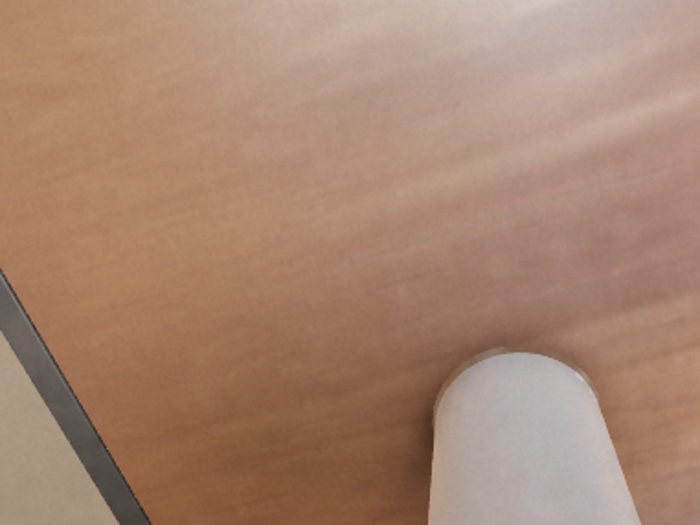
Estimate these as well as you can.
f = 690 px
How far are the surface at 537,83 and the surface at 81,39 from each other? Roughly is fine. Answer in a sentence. The actual distance between the surface at 537,83 and the surface at 81,39 is close to 12cm.
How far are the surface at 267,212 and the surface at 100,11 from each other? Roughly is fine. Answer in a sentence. The actual distance between the surface at 267,212 and the surface at 100,11 is close to 7cm.
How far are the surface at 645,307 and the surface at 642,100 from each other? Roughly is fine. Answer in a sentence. The actual distance between the surface at 645,307 and the surface at 642,100 is close to 6cm.
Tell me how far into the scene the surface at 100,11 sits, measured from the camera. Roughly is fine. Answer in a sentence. The z-distance from the camera to the surface at 100,11 is 19cm.
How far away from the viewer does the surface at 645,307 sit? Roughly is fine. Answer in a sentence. Relative to the camera, the surface at 645,307 sits at a depth of 19cm.
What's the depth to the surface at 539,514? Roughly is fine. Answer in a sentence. The distance from the camera to the surface at 539,514 is 13cm.
